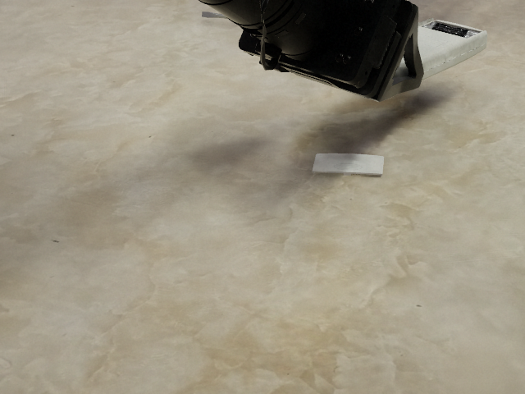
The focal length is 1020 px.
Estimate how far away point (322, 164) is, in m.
0.709
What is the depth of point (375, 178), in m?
0.694
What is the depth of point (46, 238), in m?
0.634
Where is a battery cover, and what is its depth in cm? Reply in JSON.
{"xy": [371, 162], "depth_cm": 70.9}
